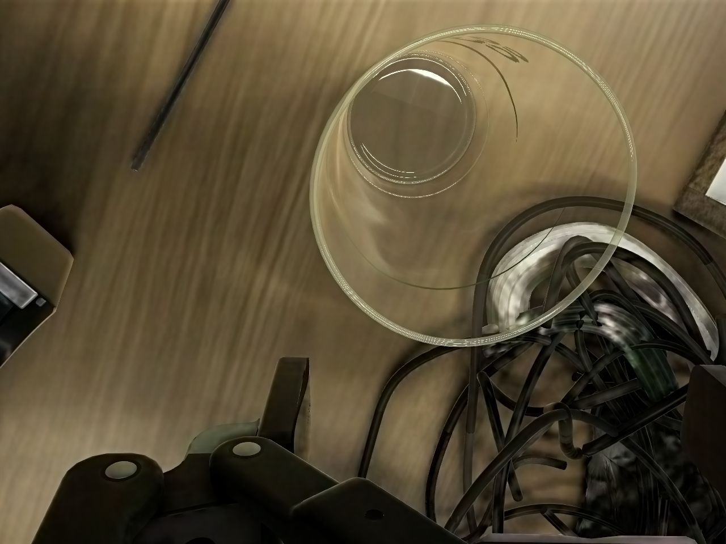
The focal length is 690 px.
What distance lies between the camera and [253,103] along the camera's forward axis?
28.7cm

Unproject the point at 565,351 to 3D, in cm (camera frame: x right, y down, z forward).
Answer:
(9.4, 3.7, 32.3)

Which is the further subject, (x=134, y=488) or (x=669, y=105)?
(x=669, y=105)

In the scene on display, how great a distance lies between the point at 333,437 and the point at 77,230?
0.522 ft

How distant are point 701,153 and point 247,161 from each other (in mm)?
207

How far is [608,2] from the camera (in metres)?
0.289

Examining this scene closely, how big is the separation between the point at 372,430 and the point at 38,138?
204 millimetres

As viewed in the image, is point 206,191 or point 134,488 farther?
point 206,191

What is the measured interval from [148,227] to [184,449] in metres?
0.117

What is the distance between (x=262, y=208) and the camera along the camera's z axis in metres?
0.305

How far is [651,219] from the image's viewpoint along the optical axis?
0.323 metres

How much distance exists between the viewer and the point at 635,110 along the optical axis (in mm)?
309

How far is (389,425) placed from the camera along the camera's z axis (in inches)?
14.04

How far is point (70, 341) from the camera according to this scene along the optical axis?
317 mm

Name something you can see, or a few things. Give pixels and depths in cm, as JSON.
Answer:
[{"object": "clear plastic cup", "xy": [464, 131], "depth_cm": 30.1}]

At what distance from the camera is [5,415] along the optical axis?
328mm

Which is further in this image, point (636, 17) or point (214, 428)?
point (636, 17)

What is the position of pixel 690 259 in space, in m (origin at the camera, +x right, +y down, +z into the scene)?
(0.161, -0.006, 0.341)
